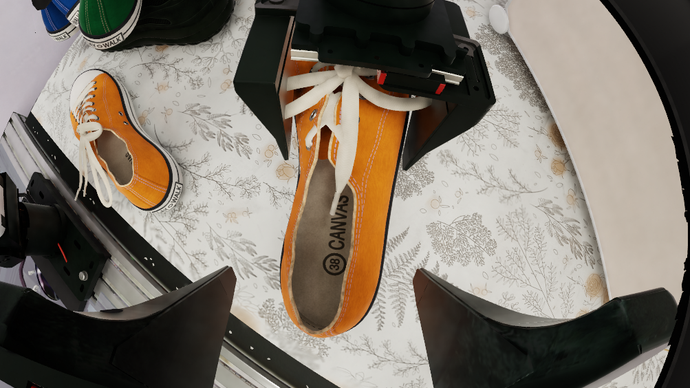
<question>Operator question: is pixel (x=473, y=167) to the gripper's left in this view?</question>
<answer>no</answer>
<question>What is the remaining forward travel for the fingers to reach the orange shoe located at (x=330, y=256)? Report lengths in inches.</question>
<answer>Looks like 1.6in.</answer>
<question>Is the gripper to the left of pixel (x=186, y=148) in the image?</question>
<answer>no</answer>
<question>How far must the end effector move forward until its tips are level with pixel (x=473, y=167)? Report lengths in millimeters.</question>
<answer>Approx. 159mm.</answer>
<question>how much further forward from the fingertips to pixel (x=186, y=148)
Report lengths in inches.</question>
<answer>7.6in more.</answer>
